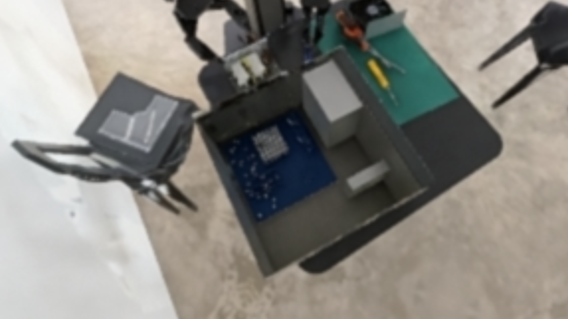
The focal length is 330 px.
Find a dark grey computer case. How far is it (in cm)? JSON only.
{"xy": [307, 131], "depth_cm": 97.1}
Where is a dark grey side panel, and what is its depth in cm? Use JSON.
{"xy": [139, 129], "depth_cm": 130.4}
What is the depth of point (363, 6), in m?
1.14
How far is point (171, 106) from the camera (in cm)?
134.2
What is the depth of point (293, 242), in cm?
86.2
